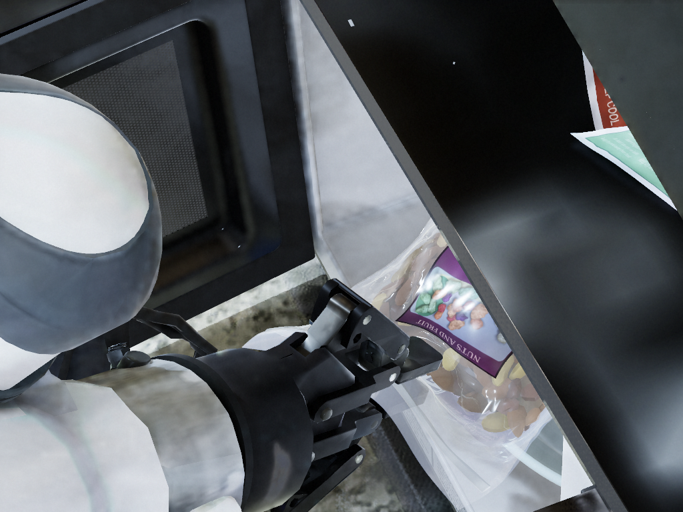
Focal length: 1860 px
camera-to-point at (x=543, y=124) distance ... 32.4 inches
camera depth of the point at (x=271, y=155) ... 40.7 inches
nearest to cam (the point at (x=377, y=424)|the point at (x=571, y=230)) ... the point at (x=571, y=230)
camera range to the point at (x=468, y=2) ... 34.5 inches
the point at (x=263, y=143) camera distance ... 40.4 inches
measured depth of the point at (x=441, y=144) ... 32.2 inches
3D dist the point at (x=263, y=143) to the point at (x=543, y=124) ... 9.5 inches
